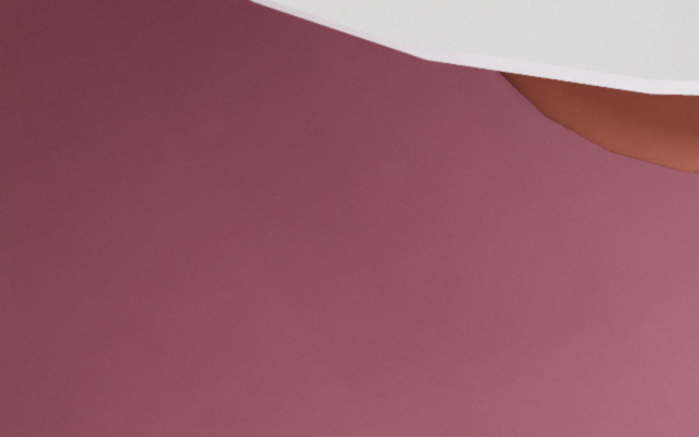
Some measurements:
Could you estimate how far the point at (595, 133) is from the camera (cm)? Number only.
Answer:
114.0
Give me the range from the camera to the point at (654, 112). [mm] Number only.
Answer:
1127
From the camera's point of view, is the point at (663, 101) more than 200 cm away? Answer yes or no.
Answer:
no
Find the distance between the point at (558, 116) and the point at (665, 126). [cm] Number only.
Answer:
11.0
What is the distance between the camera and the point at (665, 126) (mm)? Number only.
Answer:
1119
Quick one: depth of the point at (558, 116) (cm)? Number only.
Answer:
115.9
